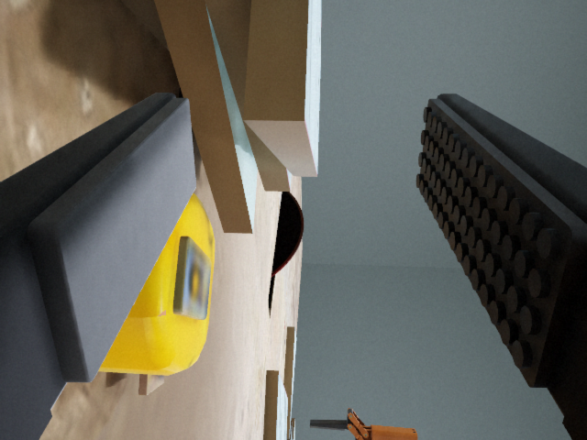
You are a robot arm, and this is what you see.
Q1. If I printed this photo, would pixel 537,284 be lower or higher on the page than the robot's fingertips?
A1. lower

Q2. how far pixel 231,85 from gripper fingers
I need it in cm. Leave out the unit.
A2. 10

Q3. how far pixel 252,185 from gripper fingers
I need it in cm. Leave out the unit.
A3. 16

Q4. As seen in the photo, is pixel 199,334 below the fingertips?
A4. yes

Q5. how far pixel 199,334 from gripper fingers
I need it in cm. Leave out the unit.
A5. 9

